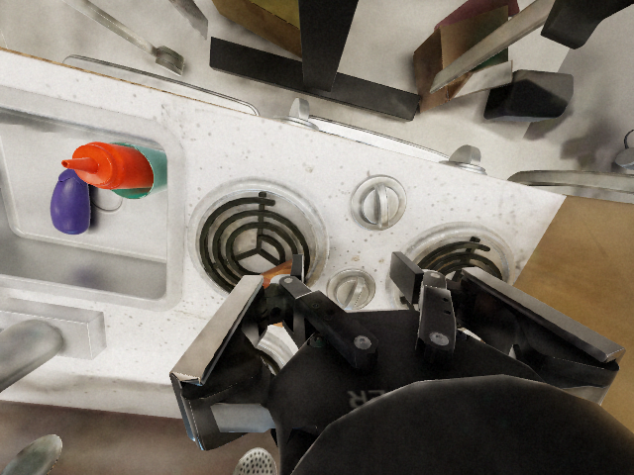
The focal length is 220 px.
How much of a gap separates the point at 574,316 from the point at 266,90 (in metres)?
0.779

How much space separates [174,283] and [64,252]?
0.162 meters

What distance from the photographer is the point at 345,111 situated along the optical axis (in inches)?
26.64

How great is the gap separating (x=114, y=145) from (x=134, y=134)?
0.017 meters

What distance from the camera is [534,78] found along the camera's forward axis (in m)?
0.588

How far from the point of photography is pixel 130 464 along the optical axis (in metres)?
0.247

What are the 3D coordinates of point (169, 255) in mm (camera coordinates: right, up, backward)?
(-144, -18, -215)

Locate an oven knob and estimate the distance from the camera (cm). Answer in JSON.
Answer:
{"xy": [302, 113], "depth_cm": 20.9}

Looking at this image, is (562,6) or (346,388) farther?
(562,6)

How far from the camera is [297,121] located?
208 millimetres

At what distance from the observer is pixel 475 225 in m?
0.210

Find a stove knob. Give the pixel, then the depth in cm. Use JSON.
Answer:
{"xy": [378, 208], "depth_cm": 19.2}

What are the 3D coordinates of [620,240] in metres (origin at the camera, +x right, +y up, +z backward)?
(0.238, -0.003, -0.171)

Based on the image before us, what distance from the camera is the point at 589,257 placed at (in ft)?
0.613

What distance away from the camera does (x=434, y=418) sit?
0.033m

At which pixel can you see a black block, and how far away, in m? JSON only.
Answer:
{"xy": [521, 106], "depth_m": 0.609}

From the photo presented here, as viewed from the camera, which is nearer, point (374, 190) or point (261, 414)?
point (261, 414)

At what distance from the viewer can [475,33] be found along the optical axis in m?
0.511

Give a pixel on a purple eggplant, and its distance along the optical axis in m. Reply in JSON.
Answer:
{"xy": [70, 214], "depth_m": 0.241}

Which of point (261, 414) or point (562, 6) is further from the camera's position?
point (562, 6)

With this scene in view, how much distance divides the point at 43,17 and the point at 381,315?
1083 mm
